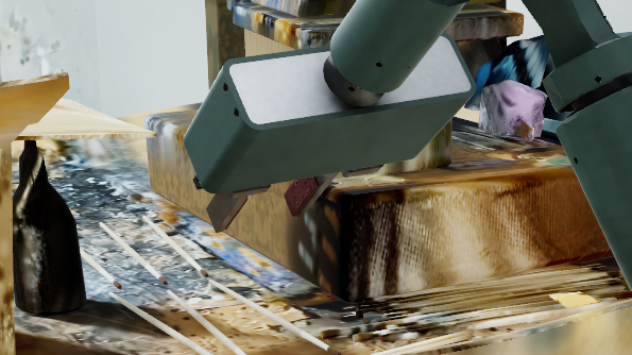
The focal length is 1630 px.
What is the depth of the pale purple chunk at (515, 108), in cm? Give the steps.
Actual span ~ 5.4 cm
Edges: (480, 102), (542, 114)
Apparent span = sqrt((542 - 480)**2 + (114 - 102)**2) = 63 px
Depth = focal length * actual span / apparent span = 1630 * 5.4 / 63 = 139.7 cm
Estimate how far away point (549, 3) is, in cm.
80.7
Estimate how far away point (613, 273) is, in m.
1.23
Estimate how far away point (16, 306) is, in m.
1.21
